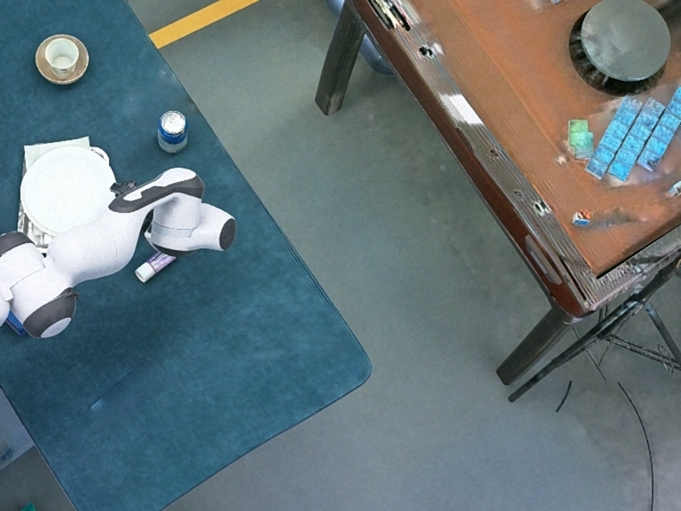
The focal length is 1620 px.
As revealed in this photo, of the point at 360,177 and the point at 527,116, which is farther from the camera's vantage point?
the point at 360,177

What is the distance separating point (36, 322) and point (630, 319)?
207.5cm

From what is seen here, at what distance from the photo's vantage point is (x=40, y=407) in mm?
3519

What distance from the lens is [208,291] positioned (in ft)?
11.937

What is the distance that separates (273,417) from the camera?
357.3 centimetres

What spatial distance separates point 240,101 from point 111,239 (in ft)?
5.117

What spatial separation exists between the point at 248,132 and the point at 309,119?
0.182 meters

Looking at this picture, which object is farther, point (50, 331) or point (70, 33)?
point (70, 33)

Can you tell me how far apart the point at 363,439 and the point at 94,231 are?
58.54 inches

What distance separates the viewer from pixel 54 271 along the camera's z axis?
3082mm

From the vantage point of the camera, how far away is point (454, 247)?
15.033ft

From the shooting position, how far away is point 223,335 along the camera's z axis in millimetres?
3613

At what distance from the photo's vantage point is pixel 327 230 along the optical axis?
4.553 m

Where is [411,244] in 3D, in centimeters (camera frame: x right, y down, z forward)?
(20.2, -3.1, 457.0)

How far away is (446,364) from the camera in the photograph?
448.1cm

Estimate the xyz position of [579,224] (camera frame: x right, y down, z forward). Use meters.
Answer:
(0.561, -0.072, 3.794)
